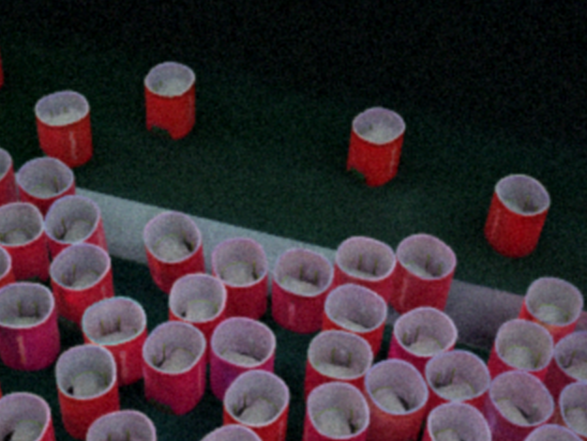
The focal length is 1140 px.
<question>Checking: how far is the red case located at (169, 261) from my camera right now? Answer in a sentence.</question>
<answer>That's 56.9 centimeters.</answer>
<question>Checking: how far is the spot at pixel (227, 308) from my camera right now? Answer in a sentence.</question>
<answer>That's 57.8 centimeters.</answer>
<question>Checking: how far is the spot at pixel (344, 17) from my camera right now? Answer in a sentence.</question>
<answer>That's 78.0 centimeters.</answer>
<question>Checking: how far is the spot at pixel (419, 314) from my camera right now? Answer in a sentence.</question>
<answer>That's 56.0 centimeters.</answer>
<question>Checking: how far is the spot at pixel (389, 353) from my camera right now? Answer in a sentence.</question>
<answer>That's 56.2 centimeters.</answer>
